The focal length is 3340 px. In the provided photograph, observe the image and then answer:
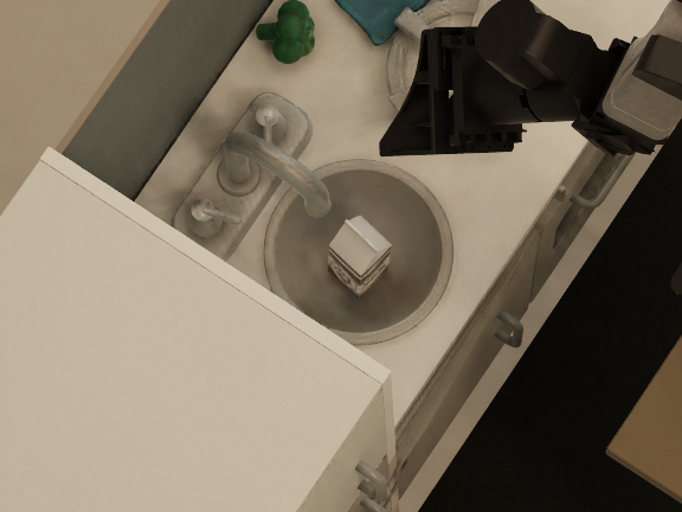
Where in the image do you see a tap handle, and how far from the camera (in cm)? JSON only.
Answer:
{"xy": [274, 122], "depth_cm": 276.9}

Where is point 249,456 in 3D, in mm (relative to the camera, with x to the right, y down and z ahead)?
(-66, 144, 2398)

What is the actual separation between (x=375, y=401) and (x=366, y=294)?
424 mm

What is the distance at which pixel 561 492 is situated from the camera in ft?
10.64

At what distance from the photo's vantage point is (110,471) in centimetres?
239.9

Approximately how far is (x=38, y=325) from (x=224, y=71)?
48.0 centimetres

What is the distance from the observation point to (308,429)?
2.40 m

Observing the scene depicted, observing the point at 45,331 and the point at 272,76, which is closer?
the point at 45,331

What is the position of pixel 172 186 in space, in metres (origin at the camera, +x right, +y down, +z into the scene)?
(-0.143, -0.059, 2.819)

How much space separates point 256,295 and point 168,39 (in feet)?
0.92

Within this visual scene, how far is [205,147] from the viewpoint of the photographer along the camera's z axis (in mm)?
2825

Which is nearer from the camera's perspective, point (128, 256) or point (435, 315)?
point (128, 256)

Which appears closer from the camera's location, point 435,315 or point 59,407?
point 59,407

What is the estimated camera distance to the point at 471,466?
3252 millimetres

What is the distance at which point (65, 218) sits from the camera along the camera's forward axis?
243.9 centimetres

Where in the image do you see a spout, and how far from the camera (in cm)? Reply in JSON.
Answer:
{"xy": [308, 189], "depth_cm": 266.2}

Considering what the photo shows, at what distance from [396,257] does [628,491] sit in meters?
0.51

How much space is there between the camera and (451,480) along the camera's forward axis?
325.0 cm

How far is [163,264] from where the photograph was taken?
2430 mm
